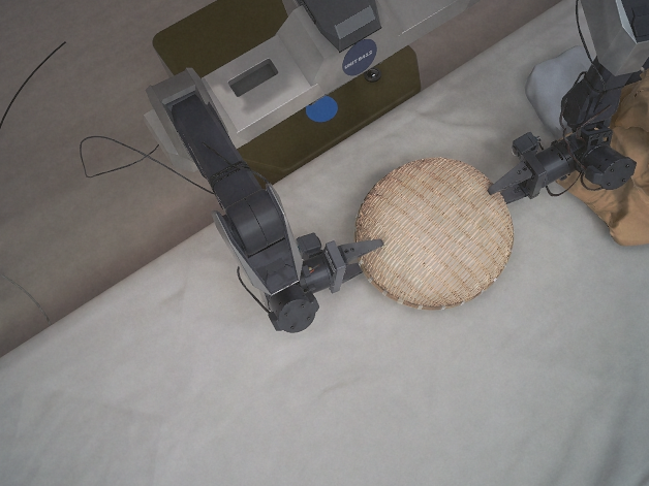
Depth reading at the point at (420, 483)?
approximately 851 mm
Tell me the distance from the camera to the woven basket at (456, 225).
approximately 900 mm
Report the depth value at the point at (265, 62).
approximately 1029 mm
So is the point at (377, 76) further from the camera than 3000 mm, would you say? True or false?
false
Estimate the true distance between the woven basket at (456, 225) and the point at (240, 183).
approximately 384 mm
